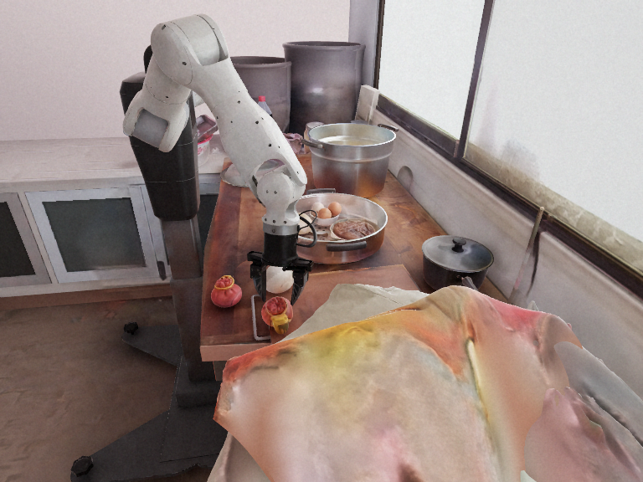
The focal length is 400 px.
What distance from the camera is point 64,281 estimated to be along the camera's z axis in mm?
2167

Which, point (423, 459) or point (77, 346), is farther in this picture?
point (77, 346)

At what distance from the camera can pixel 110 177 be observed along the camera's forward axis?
76.12 inches

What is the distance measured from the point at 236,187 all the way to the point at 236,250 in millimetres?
534

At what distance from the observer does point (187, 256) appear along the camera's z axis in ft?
4.420

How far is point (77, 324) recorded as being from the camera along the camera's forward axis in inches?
83.30

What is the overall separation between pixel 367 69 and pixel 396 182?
0.749m

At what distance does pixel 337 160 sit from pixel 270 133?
777mm

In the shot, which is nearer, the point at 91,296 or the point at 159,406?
the point at 159,406

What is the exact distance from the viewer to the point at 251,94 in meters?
2.036

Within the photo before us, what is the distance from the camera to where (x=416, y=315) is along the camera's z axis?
1.693 feet

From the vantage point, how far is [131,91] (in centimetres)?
103.2

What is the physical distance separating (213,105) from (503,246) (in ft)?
2.570

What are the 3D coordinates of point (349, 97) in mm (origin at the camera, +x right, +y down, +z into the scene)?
(151, -775, 2167)

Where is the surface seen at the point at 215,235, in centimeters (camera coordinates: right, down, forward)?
(-35.0, -1.8, 132.6)

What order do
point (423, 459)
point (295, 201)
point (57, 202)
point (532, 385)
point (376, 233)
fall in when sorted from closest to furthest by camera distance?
point (423, 459) < point (532, 385) < point (295, 201) < point (376, 233) < point (57, 202)

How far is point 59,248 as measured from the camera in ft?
6.825
